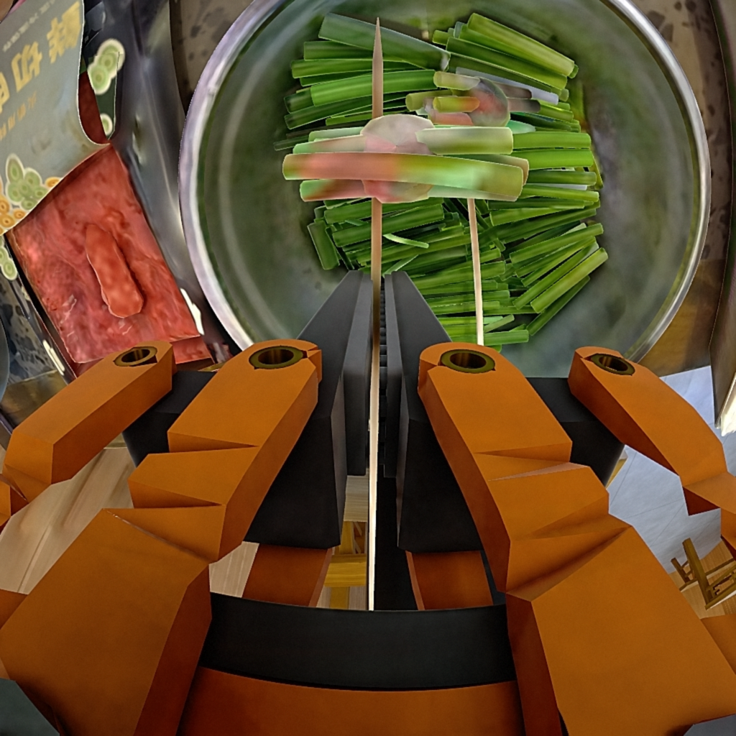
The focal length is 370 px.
Input: Tell me the distance from the camera to the scallion length @ (513, 338). No need to be exact.
Output: 18cm
Input: If you stretched a string from the thin green vegetable stick @ (523, 138) straight to the red meat slice @ (106, 262), how long would it be? No need to be exact.
Output: 21cm
Input: Between the point at (346, 526) and the point at (663, 140), what's closest to the camera?
Output: the point at (663, 140)
